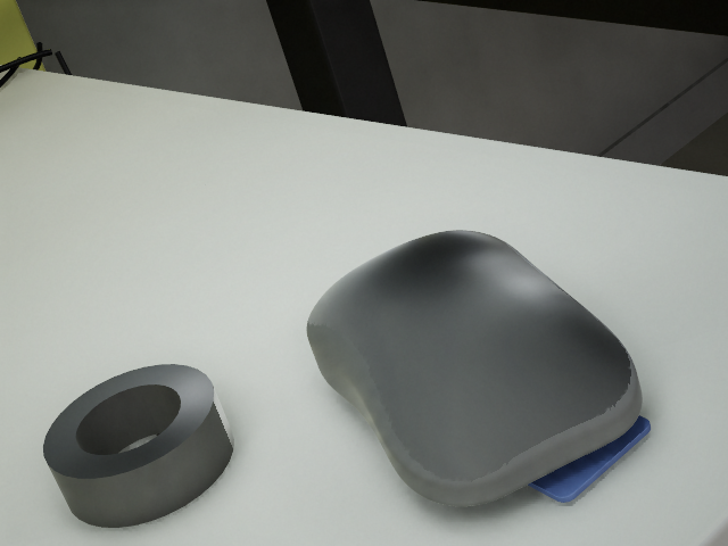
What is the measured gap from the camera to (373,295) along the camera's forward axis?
39.7 cm

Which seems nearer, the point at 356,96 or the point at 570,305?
the point at 570,305

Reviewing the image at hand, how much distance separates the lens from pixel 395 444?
0.368 m

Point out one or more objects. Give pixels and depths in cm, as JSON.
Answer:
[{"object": "tape roll", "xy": [99, 422], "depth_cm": 43.0}, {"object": "mouse", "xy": [531, 394], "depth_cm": 36.3}]

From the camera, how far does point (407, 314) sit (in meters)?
0.384

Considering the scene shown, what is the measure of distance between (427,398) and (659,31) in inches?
64.54

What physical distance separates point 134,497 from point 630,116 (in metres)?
1.603

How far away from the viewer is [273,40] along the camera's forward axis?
1.519m

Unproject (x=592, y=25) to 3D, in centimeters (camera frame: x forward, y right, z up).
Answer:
(183.6, 28.8, 31.2)

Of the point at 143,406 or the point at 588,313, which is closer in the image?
the point at 588,313

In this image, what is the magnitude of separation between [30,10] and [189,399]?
992 mm

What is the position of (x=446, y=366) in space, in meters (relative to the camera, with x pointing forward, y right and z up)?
(0.370, 0.021, -0.024)

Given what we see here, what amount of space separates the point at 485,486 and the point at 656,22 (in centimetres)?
45.0

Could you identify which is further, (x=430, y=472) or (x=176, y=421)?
(x=176, y=421)

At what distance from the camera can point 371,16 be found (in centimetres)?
98.7

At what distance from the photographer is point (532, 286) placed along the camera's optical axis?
15.26 inches

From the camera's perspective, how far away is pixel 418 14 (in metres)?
1.642

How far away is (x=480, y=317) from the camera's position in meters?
0.377
